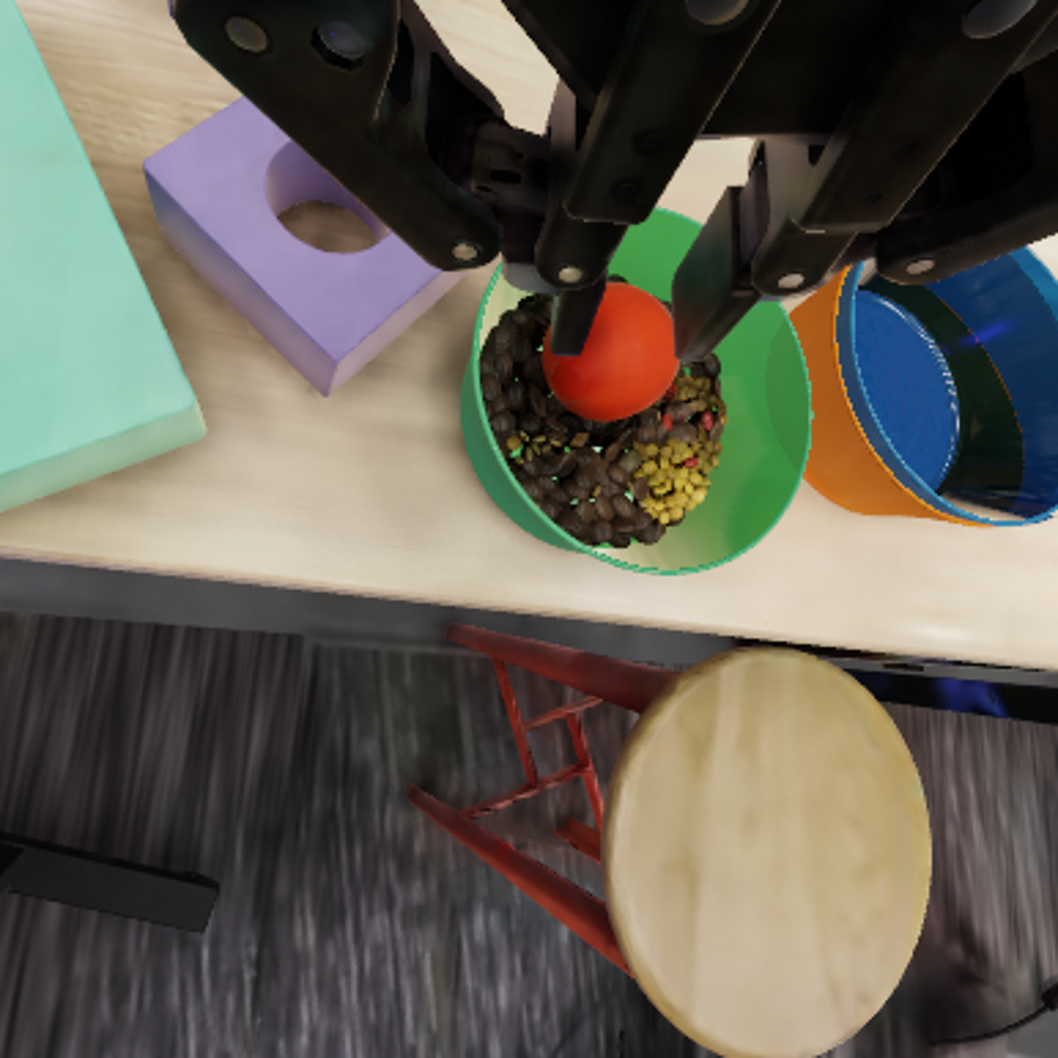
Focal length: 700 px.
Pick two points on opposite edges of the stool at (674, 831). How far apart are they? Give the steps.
Actual size ≈ 53.4 cm
Opposite edges: (510, 792), (929, 894)
Apparent size = sqrt((929 - 510)^2 + (894 - 792)^2) = 431 px
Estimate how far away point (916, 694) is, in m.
1.082
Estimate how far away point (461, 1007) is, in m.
1.137
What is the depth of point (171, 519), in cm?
21.4
